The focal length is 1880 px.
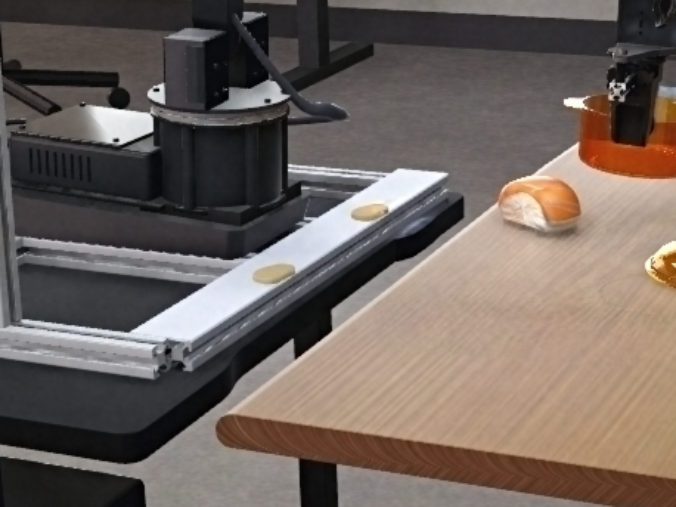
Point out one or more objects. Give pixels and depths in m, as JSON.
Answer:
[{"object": "clear orange pot", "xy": [670, 152], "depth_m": 1.196}]

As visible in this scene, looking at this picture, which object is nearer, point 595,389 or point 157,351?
point 595,389

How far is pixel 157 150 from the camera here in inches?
50.85

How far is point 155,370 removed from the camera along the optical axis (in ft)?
3.642

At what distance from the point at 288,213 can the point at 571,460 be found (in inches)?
18.60

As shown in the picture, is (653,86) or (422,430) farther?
(653,86)

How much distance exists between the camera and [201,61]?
1230mm

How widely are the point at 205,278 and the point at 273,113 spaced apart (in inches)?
4.77

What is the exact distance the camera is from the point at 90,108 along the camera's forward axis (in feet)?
4.555

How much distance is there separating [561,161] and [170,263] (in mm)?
312

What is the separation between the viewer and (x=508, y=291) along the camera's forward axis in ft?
3.662

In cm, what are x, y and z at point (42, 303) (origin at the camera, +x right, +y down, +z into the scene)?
(-19.6, 3.3, 124.9)

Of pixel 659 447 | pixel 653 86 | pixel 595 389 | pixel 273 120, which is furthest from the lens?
pixel 273 120

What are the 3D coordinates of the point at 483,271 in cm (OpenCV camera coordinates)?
(9.0, 1.1, 115.5)

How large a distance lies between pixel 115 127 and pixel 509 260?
32.4cm

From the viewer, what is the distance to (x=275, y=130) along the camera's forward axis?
1.283 metres

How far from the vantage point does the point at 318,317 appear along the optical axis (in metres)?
1.252

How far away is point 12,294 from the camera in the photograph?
1.150 m
